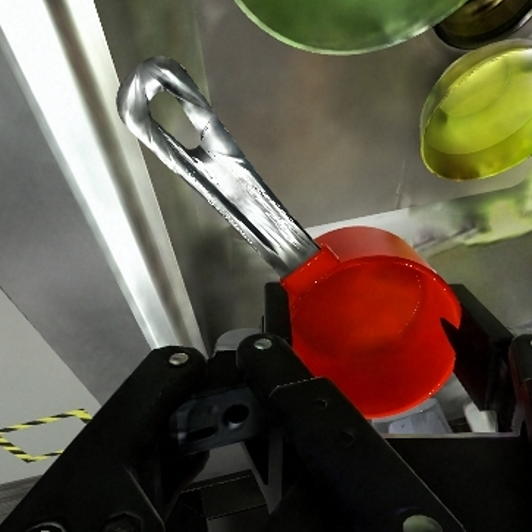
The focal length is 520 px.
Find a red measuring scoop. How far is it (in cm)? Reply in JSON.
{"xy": [374, 337], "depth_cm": 18.5}
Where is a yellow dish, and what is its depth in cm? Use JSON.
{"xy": [491, 113], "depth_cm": 41.2}
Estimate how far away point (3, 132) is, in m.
0.19
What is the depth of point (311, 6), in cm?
25.2
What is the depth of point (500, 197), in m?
0.51
